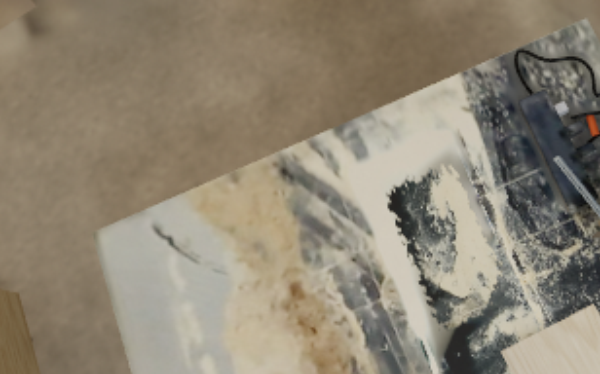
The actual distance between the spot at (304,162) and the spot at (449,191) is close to 1.0 feet.
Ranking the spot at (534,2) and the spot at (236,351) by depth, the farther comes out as the spot at (534,2).
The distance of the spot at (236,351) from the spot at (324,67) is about 4.5 feet.
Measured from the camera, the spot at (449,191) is 4.6 feet away.
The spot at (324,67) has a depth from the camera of 8.5 feet.
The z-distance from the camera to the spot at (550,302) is 4.2 feet.
